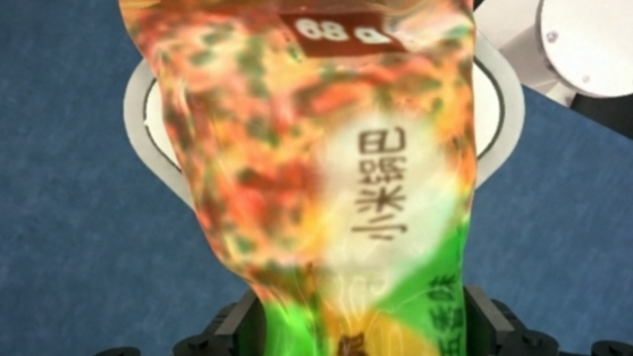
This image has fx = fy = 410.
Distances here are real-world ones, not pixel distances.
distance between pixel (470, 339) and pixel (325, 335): 5 centimeters.
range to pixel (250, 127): 12 centimeters.
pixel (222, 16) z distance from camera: 14 centimeters.
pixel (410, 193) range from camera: 12 centimeters.
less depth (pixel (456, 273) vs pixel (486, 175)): Pixel (456, 273).
